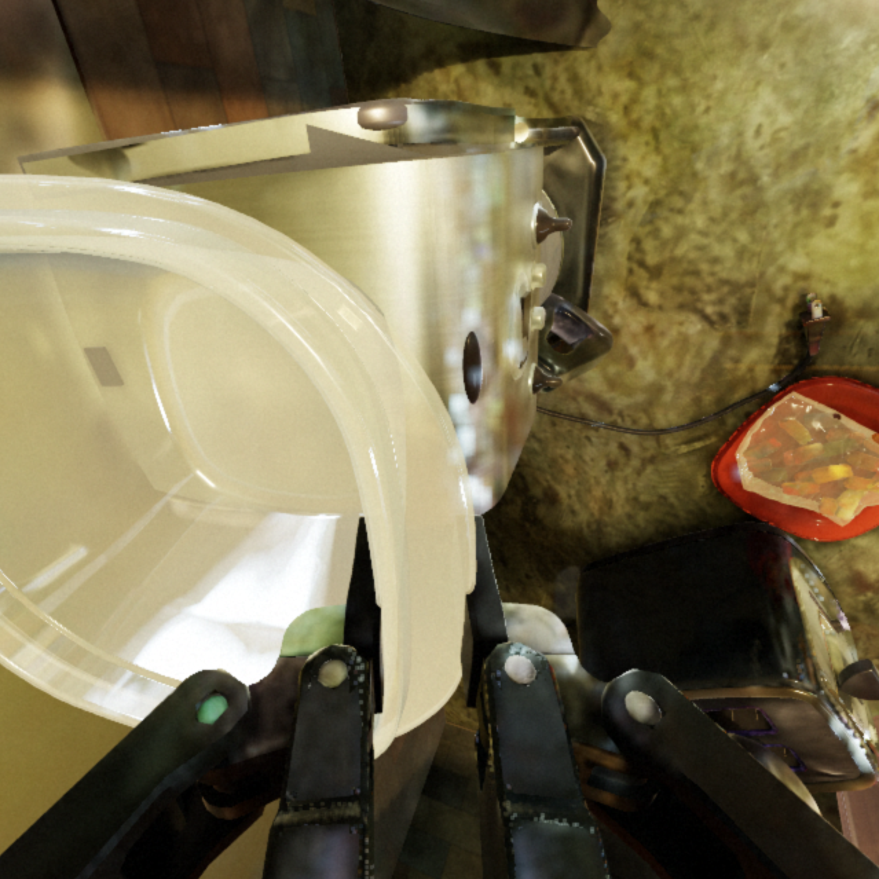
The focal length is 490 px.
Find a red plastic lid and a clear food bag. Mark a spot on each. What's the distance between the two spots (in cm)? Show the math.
Red plastic lid: at (859, 400), depth ≈ 42.5 cm
Clear food bag: at (850, 462), depth ≈ 43.7 cm
Offset in the image plane ≈ 5.5 cm
Depth offset = 43.7 − 42.5 = 1.2 cm
Total distance = √(offset in the image plane² + depth offset²) = √(5.5² + 1.2²) = 5.6 cm
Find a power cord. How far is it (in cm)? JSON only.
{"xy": [813, 325], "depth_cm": 40.2}
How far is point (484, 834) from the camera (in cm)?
7.8
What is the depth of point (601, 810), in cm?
8.3
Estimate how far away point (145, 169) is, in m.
0.19
